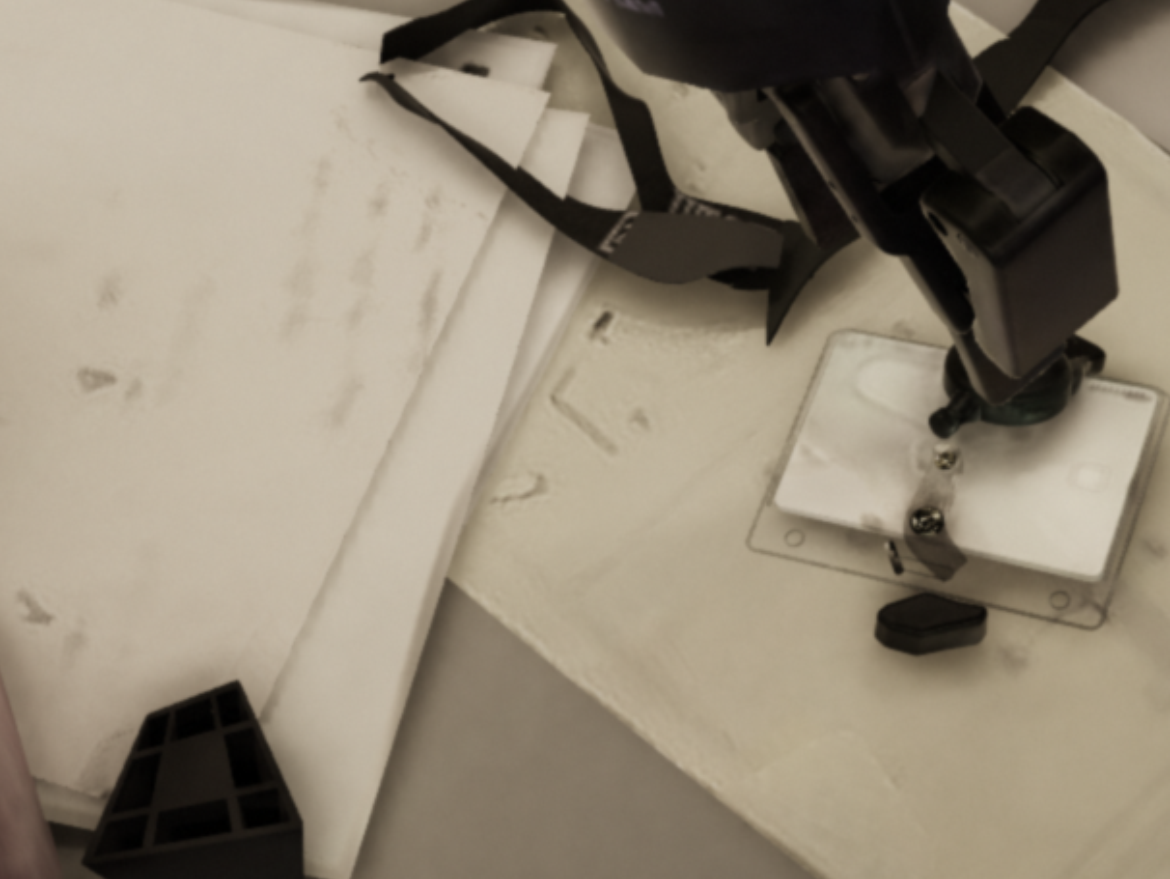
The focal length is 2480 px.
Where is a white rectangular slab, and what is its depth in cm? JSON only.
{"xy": [1062, 476], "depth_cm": 58.9}
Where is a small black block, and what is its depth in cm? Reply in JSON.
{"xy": [201, 814], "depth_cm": 54.9}
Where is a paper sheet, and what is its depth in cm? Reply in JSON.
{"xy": [334, 783], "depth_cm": 57.1}
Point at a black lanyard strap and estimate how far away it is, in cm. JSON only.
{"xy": [752, 261], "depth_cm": 62.1}
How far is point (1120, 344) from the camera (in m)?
0.621
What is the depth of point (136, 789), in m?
0.554
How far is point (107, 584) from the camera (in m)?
0.595
